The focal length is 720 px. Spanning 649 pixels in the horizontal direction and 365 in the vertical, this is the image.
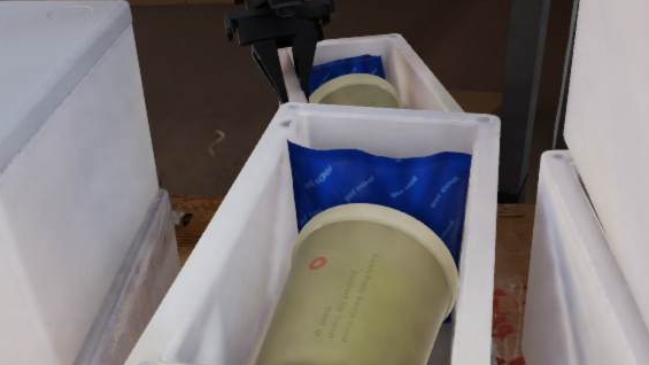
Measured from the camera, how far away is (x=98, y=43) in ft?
1.69

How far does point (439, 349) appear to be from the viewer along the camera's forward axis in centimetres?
47.9

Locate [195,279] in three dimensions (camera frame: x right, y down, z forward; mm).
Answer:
(-59, 45, 331)

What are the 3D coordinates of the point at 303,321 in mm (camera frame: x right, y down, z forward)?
(-11, 73, 371)

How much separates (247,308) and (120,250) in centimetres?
20.6

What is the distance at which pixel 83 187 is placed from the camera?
0.49 m

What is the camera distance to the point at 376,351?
0.36m

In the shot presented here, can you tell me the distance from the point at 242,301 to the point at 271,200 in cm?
7.0

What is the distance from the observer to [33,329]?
1.405 feet

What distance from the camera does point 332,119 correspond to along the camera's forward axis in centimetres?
47.4

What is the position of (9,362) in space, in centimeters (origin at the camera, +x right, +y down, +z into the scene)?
(-19.5, 11.2, 44.5)

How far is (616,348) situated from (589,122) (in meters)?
0.13

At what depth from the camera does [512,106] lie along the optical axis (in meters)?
1.16

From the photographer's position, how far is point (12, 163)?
0.40 meters

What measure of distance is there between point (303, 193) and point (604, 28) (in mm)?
208

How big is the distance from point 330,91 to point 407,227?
336 mm

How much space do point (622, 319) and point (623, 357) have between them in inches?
0.67

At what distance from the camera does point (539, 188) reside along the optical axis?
0.42 m
